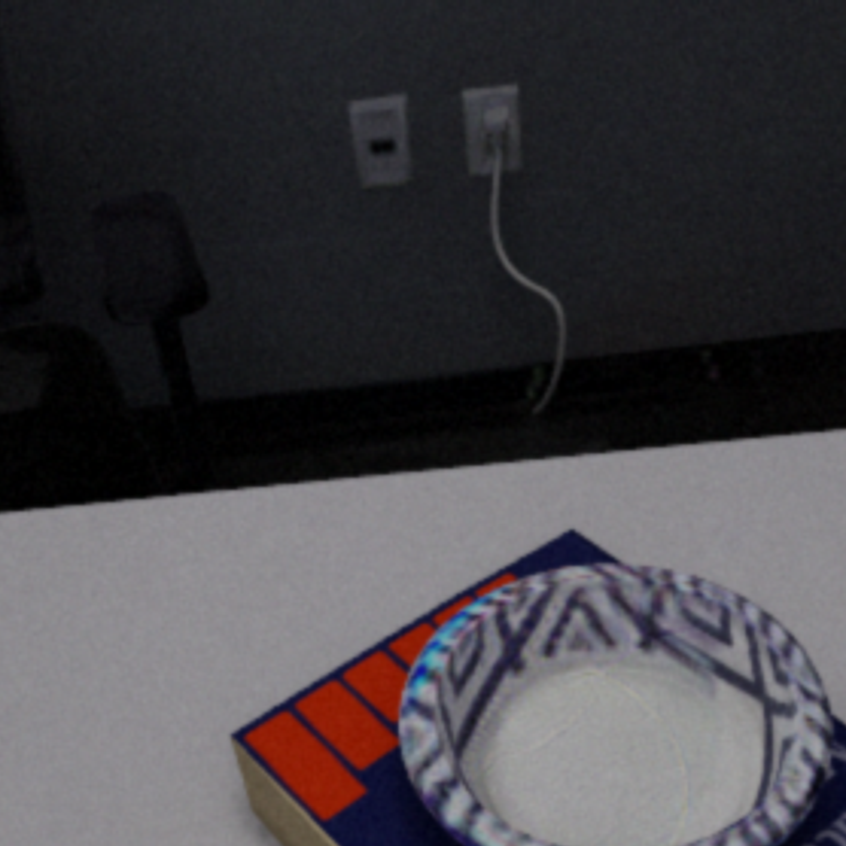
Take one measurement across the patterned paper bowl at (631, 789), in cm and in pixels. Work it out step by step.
Physical size ≈ 15.1 cm
Edge pixels: (399, 728), (833, 728)
Size in pixels = 833 - 399 = 434 px
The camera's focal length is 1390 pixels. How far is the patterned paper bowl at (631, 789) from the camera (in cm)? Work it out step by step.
Distance from the camera = focal length · physical size / size in pixels = 1390 · 15.1 / 434 = 48.4 cm
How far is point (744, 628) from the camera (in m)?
0.523
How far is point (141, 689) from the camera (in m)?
0.618
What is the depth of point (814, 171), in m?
1.850
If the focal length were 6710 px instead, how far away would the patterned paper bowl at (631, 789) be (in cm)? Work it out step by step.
Distance from the camera = focal length · physical size / size in pixels = 6710 · 15.1 / 434 = 233.5 cm
